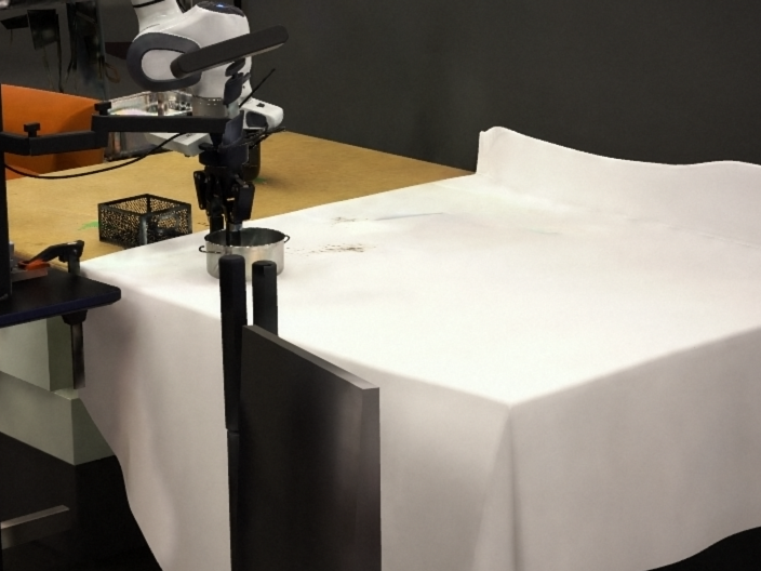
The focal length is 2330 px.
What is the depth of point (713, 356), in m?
3.041
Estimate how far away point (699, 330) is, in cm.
307.5
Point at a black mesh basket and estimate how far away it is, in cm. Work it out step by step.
Pixel: (157, 231)
Edges: (98, 229), (191, 209)
Apparent span = sqrt((191 - 98)^2 + (229 - 209)^2) = 95 px
True span ≈ 15.1 cm
Distance = focal length * true span / apparent span = 2330 * 15.1 / 95 = 370.3 cm
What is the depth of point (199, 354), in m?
3.257
